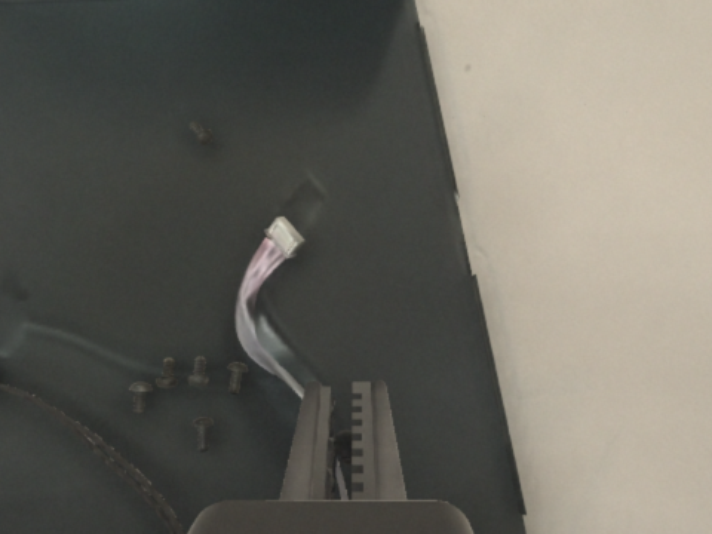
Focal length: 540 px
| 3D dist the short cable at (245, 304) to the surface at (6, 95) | 12.0 cm. |
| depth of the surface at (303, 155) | 19.9 cm. |
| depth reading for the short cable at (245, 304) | 17.5 cm. |
